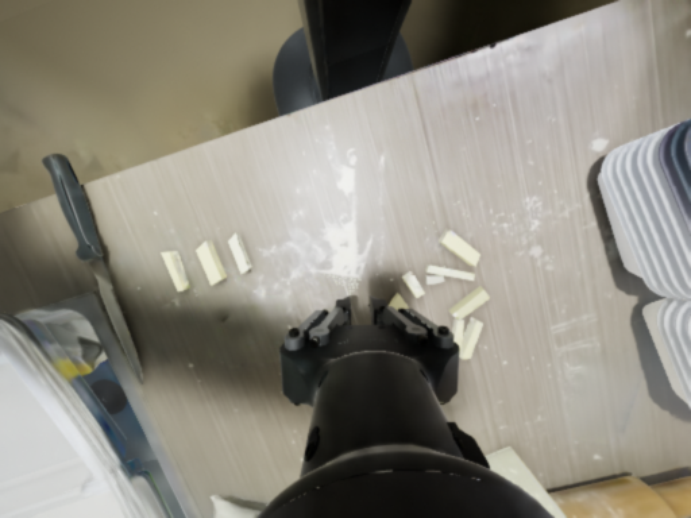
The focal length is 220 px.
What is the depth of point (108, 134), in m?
1.127
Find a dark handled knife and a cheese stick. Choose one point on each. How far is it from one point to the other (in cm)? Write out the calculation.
Dark handled knife: at (72, 194), depth ≈ 24.0 cm
Cheese stick: at (471, 337), depth ≈ 26.2 cm
Offset in the image plane ≈ 47.7 cm
Depth offset = 26.2 − 24.0 = 2.2 cm
Distance = √(offset in the image plane² + depth offset²) = √(47.7² + 2.2²) = 47.8 cm
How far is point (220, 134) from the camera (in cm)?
111.8
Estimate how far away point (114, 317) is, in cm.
27.2
